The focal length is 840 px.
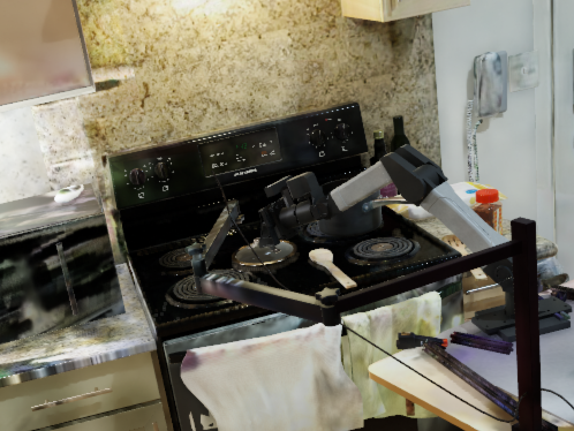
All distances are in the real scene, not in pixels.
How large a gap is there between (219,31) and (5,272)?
0.933 metres

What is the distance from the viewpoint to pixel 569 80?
2829 millimetres

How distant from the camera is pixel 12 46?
200.1 cm

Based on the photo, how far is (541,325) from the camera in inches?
72.36

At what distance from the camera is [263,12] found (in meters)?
2.474

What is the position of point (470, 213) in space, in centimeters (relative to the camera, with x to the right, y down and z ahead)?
(38.7, 0.1, 187.9)

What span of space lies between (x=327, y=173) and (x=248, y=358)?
32.72 inches

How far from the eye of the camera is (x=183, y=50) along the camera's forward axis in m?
2.433

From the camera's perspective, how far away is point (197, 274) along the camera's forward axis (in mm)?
1449

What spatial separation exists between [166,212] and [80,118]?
1.209 ft

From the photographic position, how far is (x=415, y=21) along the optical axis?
8.590 feet

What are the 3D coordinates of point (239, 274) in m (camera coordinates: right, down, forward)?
(-0.124, 0.152, 2.149)

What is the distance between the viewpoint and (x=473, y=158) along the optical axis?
2.819 metres
